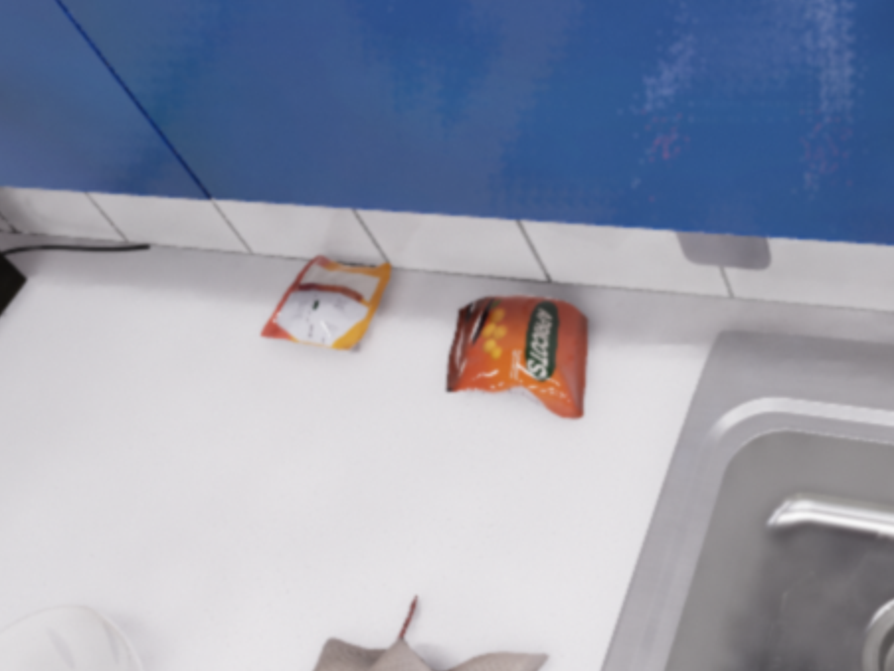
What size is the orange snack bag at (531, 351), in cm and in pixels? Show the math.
Actual size: about 13.4 cm
Edges: (455, 337), (587, 363)
Apparent size = sqrt((587 - 455)^2 + (363 - 337)^2) = 135 px
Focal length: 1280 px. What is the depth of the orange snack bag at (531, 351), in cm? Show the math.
Depth = focal length * actual size / apparent size = 1280 * 13.4 / 135 = 127.1 cm
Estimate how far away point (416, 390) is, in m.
1.303
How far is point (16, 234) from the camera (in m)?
1.703
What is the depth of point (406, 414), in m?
1.285
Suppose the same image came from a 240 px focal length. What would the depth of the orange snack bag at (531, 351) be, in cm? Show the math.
Depth = focal length * actual size / apparent size = 240 * 13.4 / 135 = 23.8 cm
